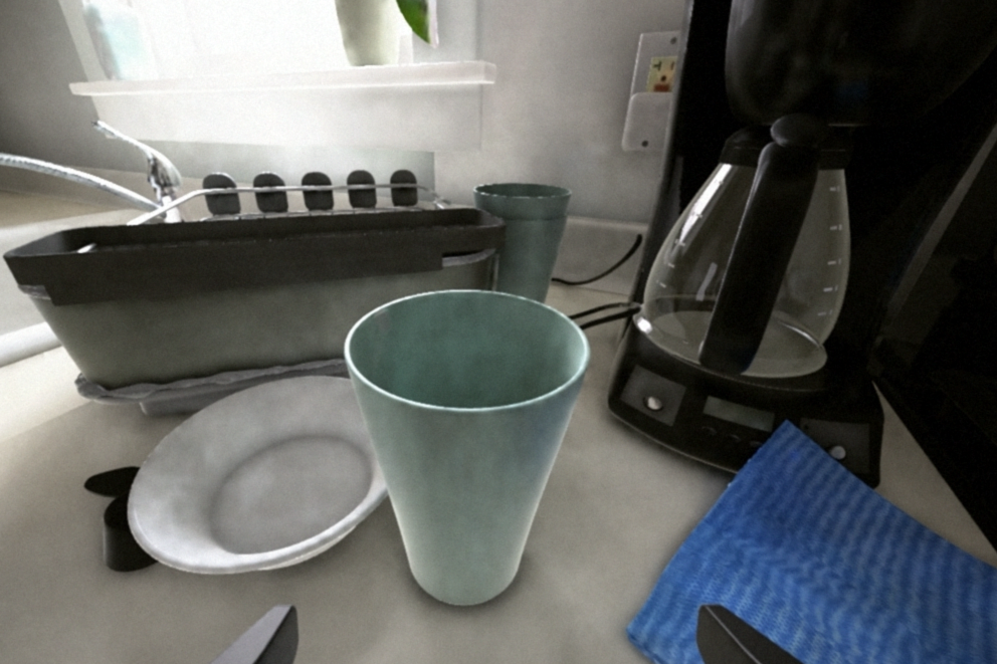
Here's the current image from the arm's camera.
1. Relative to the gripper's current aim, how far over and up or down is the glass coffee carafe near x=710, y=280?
16.2 cm to the right; 6.5 cm up
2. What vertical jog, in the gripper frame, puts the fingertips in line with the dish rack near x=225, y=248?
8.5 cm up
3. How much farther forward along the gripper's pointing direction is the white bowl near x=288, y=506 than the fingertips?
13.1 cm
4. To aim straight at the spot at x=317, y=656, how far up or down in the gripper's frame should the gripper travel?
8.5 cm down
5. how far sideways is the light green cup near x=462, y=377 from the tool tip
0.8 cm to the left
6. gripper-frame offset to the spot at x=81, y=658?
16.5 cm to the left; 8.5 cm down; 6.7 cm forward
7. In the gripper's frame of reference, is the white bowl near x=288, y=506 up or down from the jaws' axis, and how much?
5.9 cm down
